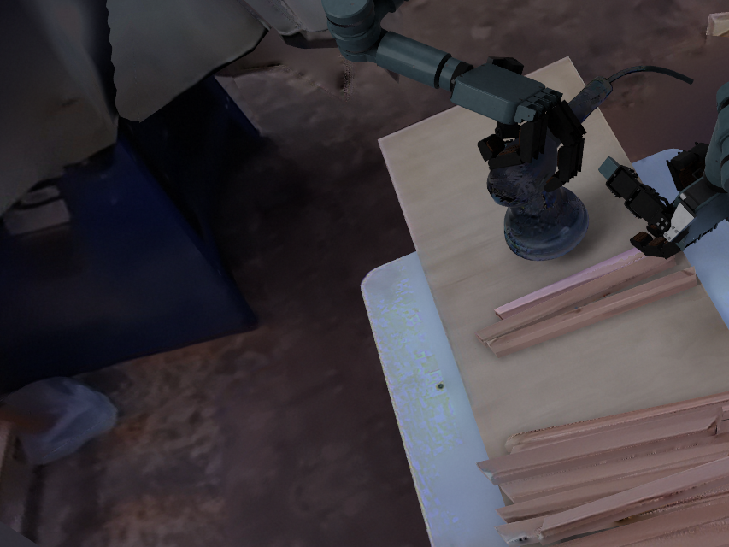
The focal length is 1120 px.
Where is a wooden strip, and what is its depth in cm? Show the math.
Position in the image: (547, 462)
Edges: (483, 474), (722, 419)
Apparent size = √((722 − 483)² + (474 − 419)²) = 245 px
True size ≈ 28.3 cm
Distance from the camera = focal length × true size / apparent size = 1120 × 28.3 / 245 = 129.4 cm
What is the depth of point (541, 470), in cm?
131.9
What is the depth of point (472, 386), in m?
1.453
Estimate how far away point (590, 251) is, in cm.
152.4
